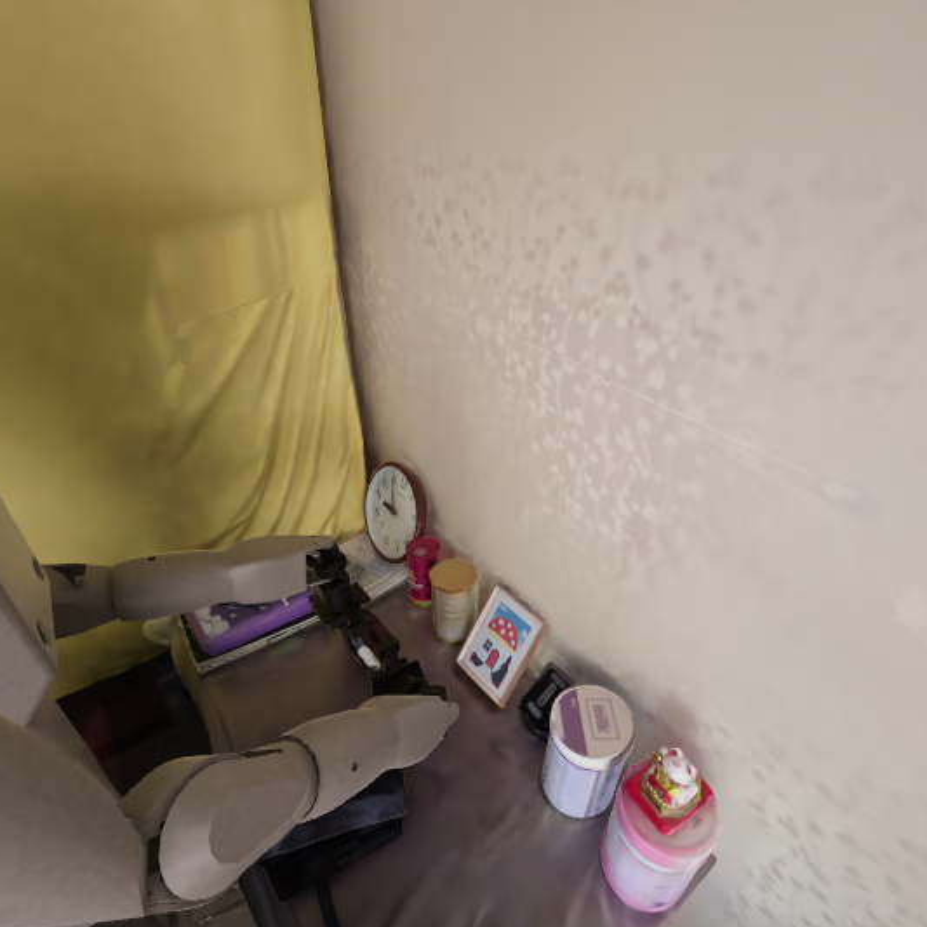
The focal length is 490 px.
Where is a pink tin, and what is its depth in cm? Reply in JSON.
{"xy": [623, 873], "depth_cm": 70.2}
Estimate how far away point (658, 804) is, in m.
0.652
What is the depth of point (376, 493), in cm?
132.7
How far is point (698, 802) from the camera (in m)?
0.667
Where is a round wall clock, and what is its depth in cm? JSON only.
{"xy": [395, 486], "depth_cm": 126.1}
